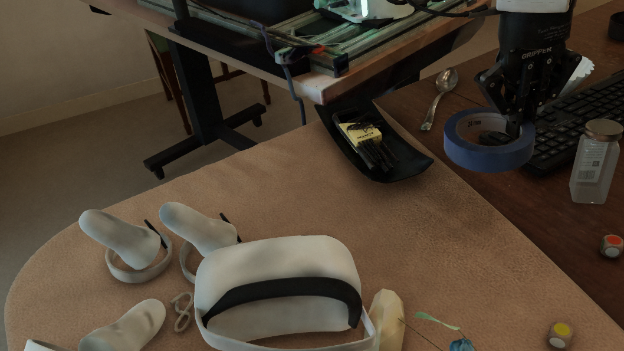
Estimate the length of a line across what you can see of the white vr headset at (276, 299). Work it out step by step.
Actual size ≈ 16.9 cm
Endpoints: (194, 309), (360, 289)
Apparent size = √((360 - 194)² + (309 - 289)²) = 167 px
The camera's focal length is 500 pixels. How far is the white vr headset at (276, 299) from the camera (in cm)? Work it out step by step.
Depth = focal length · actual size / apparent size = 500 · 16.9 / 167 = 50.6 cm
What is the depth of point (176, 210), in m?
0.550
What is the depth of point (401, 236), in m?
0.654
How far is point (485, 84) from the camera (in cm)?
56.0
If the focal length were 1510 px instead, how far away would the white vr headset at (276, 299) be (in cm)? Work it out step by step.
Depth = focal length · actual size / apparent size = 1510 · 16.9 / 167 = 152.8 cm
